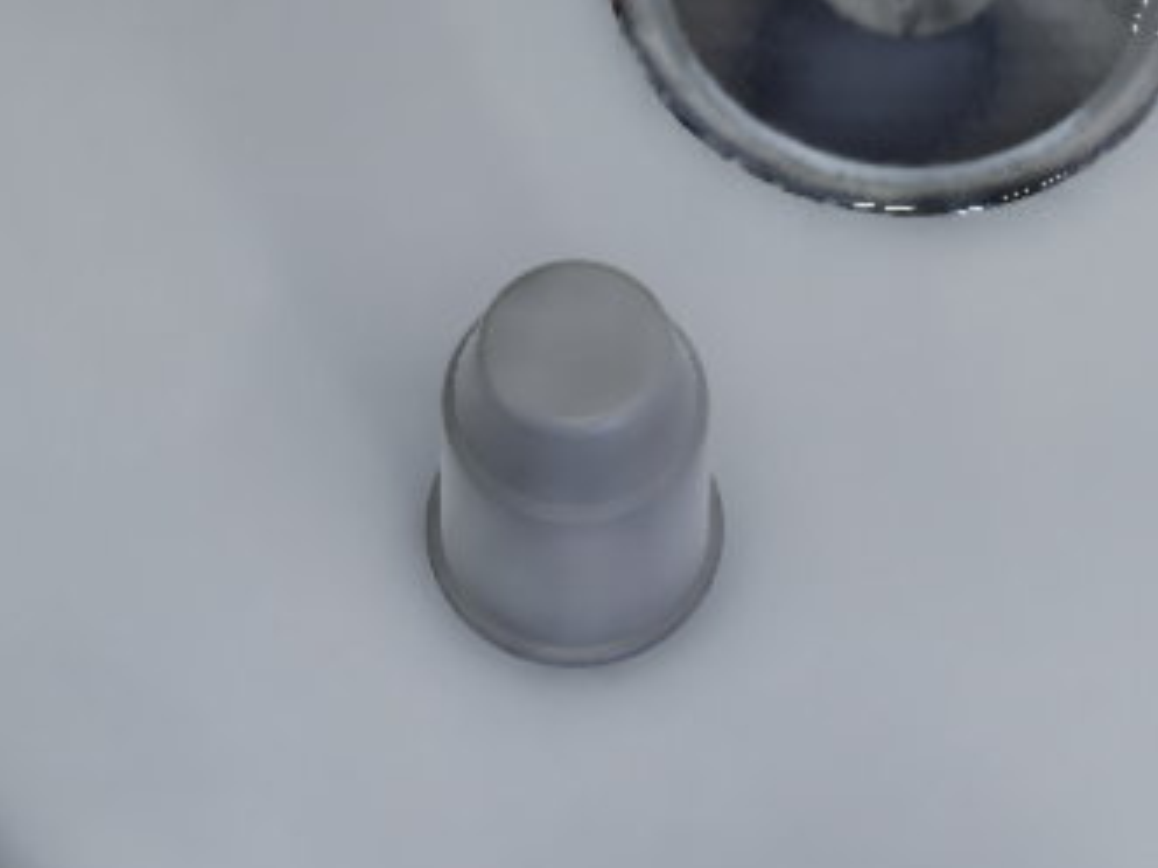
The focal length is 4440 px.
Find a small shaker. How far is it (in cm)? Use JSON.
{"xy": [592, 491], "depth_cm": 63.9}
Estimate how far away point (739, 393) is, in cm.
70.8
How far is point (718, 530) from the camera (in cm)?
69.2
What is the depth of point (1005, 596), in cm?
69.2
